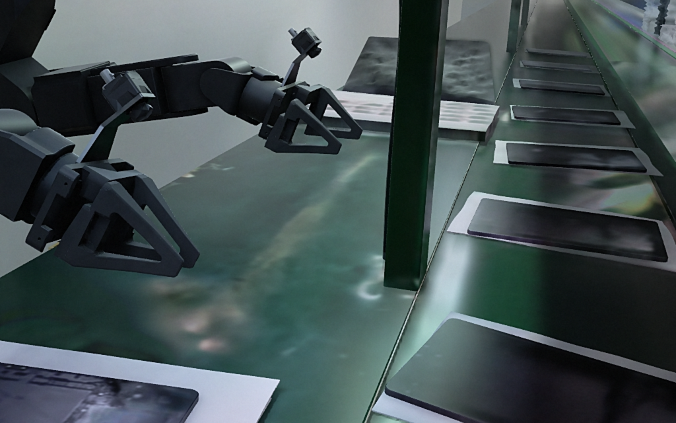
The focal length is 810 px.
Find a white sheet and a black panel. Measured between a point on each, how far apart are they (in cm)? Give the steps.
White sheet: pixel (626, 119), depth ≈ 182.3 cm
Black panel: pixel (574, 228), depth ≈ 103.1 cm
Gap in the image plane ≈ 41.4 cm
Depth gap = 182.3 - 103.1 = 79.2 cm
Total distance = sqrt(gap in the image plane^2 + depth gap^2) = sqrt(41.4^2 + 79.2^2) = 89.4 cm
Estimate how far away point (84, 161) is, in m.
0.60
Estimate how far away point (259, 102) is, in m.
1.02
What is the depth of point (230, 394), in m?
0.58
